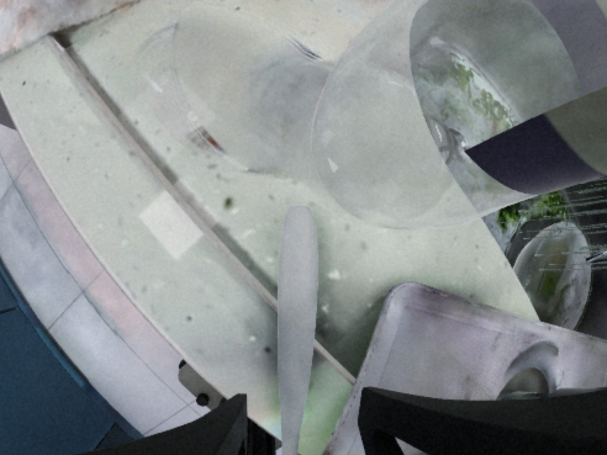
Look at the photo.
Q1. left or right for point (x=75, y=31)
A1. left

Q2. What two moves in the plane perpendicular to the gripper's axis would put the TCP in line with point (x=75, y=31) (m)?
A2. 0.123 meters left, 0.166 meters up

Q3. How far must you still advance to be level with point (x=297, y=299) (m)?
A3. ~0.023 meters

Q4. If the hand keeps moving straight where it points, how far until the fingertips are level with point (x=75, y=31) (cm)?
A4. ~5.3 centimeters

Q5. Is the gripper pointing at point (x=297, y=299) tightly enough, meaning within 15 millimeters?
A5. no

